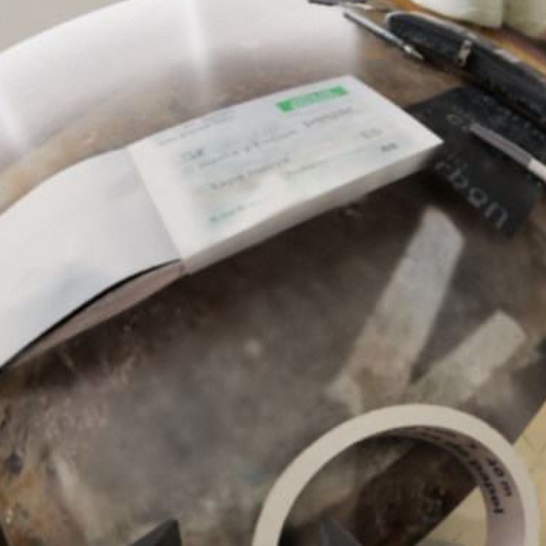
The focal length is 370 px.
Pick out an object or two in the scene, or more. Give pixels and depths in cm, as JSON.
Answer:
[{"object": "black zipper pouch", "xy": [435, 39], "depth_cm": 26.3}, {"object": "open white receipt book", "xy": [221, 188], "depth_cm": 17.4}]

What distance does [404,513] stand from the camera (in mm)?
107

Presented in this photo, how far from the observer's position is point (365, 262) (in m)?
0.165

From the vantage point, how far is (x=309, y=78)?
0.255 meters

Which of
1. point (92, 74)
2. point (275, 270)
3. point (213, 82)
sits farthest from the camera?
point (92, 74)

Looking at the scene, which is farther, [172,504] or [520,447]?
[520,447]

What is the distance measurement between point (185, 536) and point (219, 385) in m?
0.060

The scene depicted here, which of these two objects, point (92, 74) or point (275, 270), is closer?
point (275, 270)

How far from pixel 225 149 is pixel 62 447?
0.541 ft

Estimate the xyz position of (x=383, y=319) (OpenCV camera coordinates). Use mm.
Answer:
(47, 19, 150)

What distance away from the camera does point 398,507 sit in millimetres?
109

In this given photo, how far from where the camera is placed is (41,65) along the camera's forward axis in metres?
0.311

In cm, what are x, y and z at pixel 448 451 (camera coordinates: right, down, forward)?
(6.8, 6.9, 11.9)

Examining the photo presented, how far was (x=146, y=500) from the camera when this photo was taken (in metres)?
0.111

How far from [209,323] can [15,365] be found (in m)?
0.096

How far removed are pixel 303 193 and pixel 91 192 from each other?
10.9 cm

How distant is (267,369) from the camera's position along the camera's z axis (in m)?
0.139

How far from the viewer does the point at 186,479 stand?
0.116 metres
